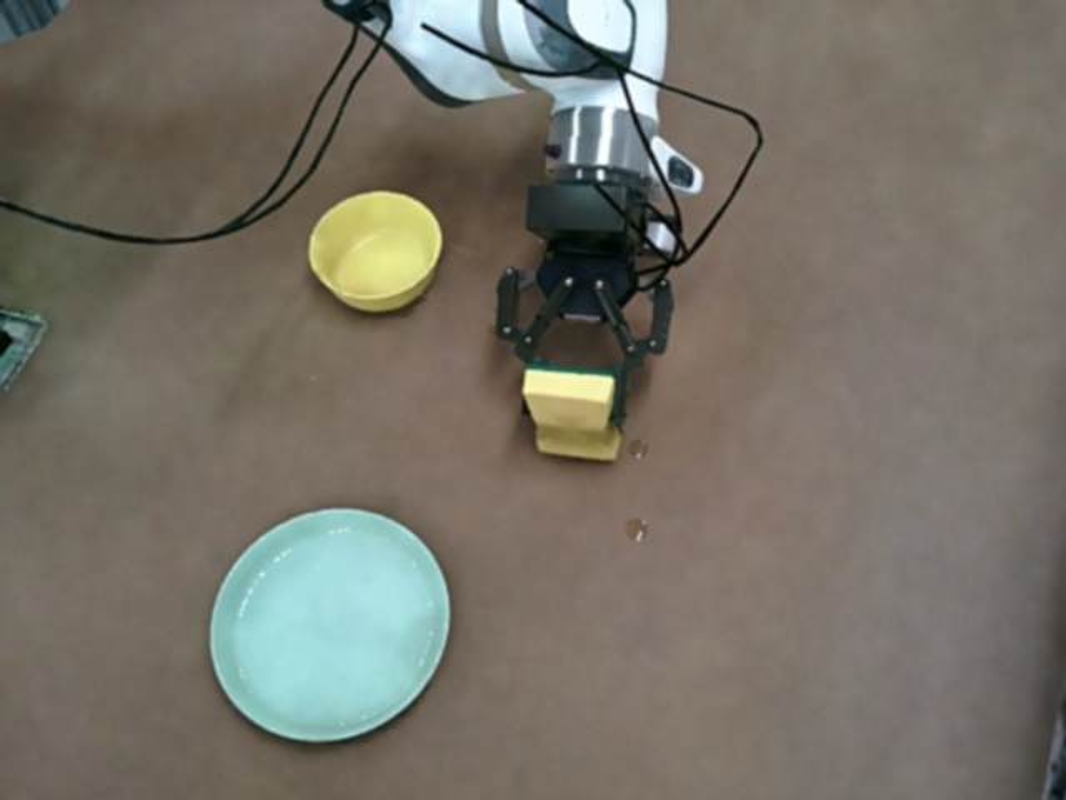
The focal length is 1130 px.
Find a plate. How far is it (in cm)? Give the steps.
Location: (325, 659)
Edge pixels: (243, 711), (416, 538)
Size in pixels = √((416 − 243)² + (711 − 538)²) = 245 px
Actual size ≈ 18.4 cm
Distance = focal length × actual size / size in pixels = 1130 × 18.4 / 245 = 84.9 cm
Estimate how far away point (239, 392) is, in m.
1.000
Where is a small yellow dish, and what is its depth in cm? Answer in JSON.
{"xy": [368, 249], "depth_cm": 106.8}
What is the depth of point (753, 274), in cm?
104.1
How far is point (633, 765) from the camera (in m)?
0.829
